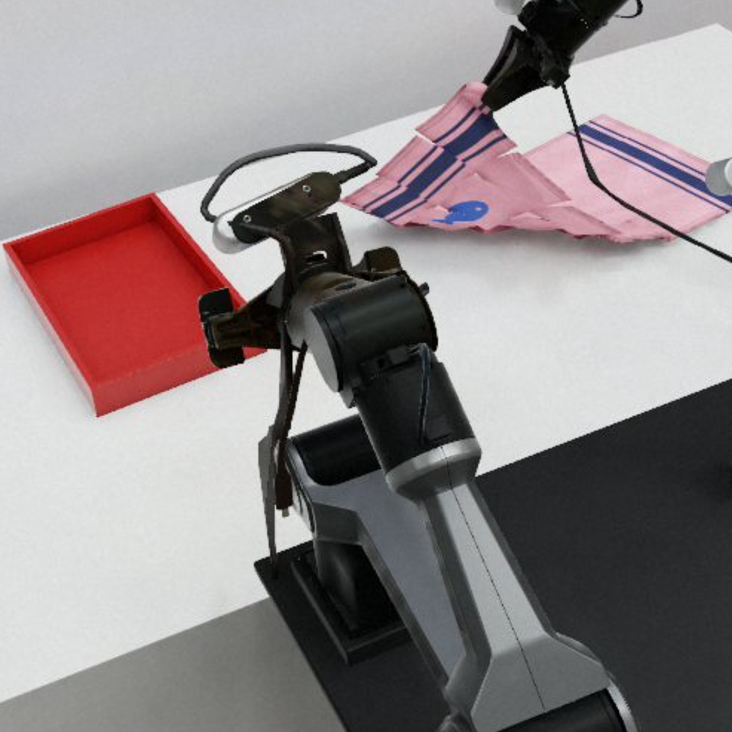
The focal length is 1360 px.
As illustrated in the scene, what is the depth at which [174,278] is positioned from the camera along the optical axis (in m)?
1.560

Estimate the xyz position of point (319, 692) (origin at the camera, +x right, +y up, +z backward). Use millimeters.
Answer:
(-45, -307, -1300)

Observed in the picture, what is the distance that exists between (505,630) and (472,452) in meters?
0.098

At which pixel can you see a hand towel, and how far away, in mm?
(406,198), 1495 mm

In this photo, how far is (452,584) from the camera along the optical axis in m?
0.767

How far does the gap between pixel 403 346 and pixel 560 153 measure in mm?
985

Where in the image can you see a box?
(137,276)

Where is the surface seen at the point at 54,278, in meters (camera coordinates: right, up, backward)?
(-0.366, 0.103, -1.575)

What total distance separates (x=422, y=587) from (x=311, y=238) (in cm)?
24.0

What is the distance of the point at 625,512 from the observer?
1144 mm

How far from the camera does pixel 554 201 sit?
4.775ft

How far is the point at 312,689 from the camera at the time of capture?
50.89 inches

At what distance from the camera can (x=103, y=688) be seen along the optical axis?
3.823 ft

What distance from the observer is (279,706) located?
1.286 metres

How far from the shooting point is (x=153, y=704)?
1.205 meters

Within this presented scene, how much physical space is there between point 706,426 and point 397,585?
430 mm
